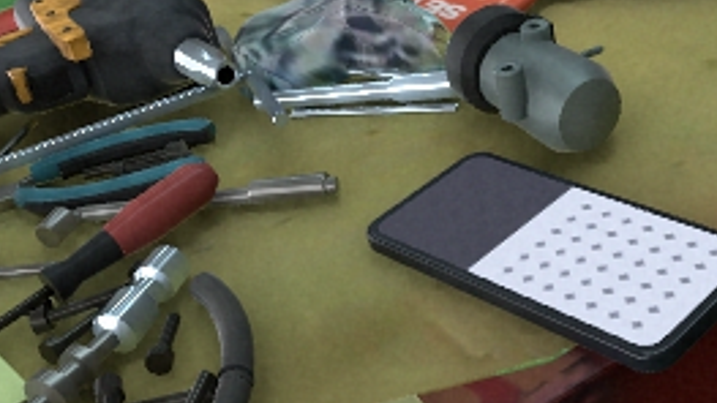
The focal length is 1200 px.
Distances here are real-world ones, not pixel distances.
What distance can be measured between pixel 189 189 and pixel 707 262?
246mm

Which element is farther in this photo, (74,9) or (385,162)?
(74,9)

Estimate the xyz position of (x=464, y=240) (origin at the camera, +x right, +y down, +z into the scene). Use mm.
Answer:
(45, 17, 510)

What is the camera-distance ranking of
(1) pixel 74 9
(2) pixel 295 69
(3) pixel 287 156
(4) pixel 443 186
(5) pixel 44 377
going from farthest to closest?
(1) pixel 74 9 → (2) pixel 295 69 → (3) pixel 287 156 → (4) pixel 443 186 → (5) pixel 44 377

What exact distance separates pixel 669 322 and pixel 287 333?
0.520ft

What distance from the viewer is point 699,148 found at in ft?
1.769

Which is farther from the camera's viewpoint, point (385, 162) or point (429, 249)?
point (385, 162)

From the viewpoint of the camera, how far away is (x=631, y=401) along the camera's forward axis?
1.480 feet

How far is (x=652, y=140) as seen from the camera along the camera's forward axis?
1.820ft

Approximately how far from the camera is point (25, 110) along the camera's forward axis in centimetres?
70.2

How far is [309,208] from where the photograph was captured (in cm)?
58.1

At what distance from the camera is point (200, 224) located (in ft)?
1.946

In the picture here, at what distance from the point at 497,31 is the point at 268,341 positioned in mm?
191

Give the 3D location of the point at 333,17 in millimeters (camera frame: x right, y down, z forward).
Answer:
(-13, -103, 677)

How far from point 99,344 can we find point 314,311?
0.087 metres

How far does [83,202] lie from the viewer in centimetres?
62.2

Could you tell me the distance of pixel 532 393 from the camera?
1.436 feet
